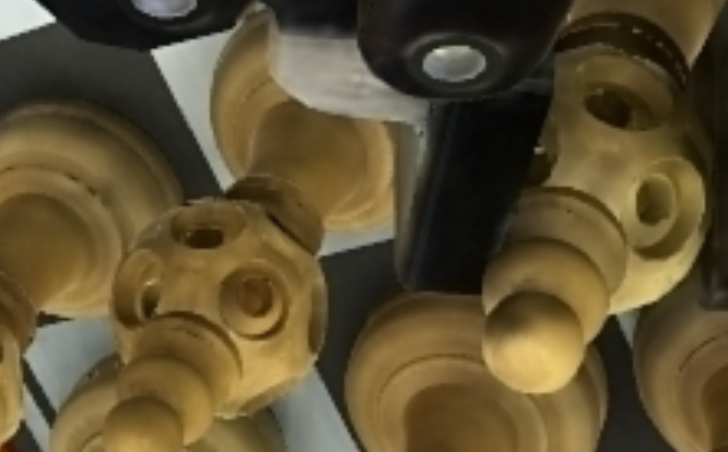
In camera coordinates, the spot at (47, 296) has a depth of 9 inches.
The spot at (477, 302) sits 9 inches from the camera.
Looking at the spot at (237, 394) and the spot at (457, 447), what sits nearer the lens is the spot at (237, 394).
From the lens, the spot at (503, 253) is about 6 inches away.
